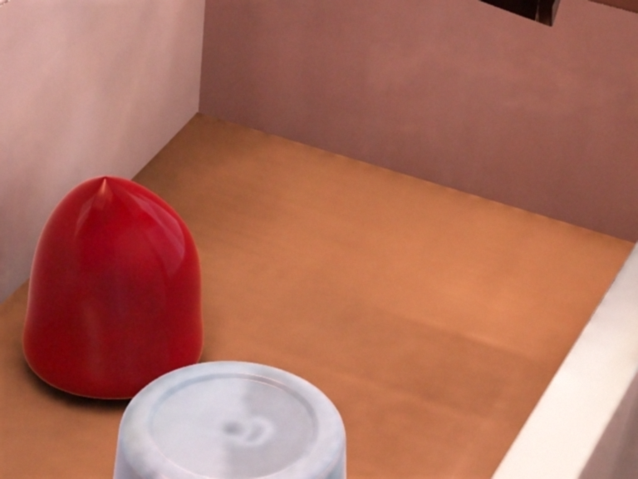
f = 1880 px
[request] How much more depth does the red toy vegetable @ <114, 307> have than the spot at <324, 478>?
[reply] Roughly 10.5 cm
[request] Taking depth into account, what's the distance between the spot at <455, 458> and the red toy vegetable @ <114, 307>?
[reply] Roughly 8.3 cm
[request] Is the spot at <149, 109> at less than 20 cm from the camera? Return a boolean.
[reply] False
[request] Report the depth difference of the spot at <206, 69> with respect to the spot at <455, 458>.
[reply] Roughly 10.3 cm
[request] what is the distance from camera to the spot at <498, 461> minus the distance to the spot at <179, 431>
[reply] Roughly 10.4 cm
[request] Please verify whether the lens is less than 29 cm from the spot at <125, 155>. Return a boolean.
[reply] False
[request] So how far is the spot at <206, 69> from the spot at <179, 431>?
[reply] Roughly 22.1 cm
